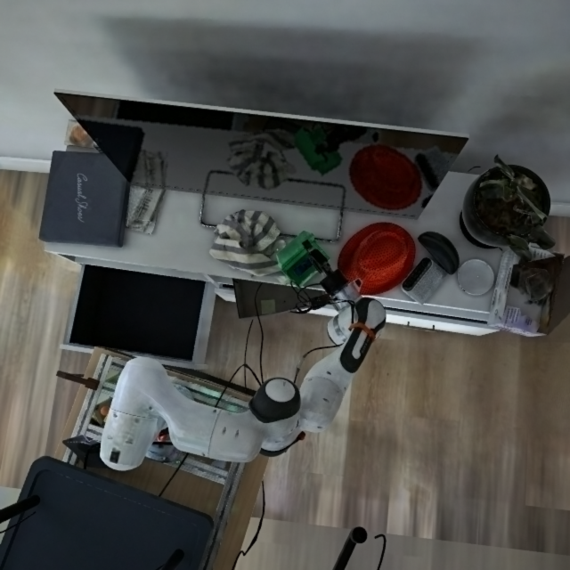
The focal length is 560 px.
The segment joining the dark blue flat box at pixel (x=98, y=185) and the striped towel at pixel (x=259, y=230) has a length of 0.56 m.
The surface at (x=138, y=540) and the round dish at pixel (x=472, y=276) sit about 1.24 m from each other.
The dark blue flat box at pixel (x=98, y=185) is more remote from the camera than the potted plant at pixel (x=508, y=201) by 0.27 m.
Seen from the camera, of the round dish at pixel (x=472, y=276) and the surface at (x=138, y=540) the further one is the round dish at pixel (x=472, y=276).
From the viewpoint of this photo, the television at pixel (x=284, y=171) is 1.54 m away.
